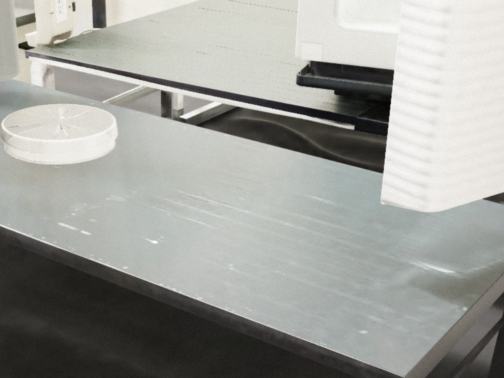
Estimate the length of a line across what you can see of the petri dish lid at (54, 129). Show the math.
True size ≈ 9.3 cm
Edge pixels: (0, 129), (117, 129)
Apparent size = 117 - 0 = 117 px
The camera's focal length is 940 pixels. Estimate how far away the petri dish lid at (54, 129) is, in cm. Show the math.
Distance from the camera = focal length · true size / apparent size = 940 · 9.3 / 117 = 74.7 cm
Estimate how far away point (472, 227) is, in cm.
64.7
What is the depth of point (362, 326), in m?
0.527
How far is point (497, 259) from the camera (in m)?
0.603
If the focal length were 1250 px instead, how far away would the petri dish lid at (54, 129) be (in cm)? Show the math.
Distance from the camera = focal length · true size / apparent size = 1250 · 9.3 / 117 = 99.4 cm
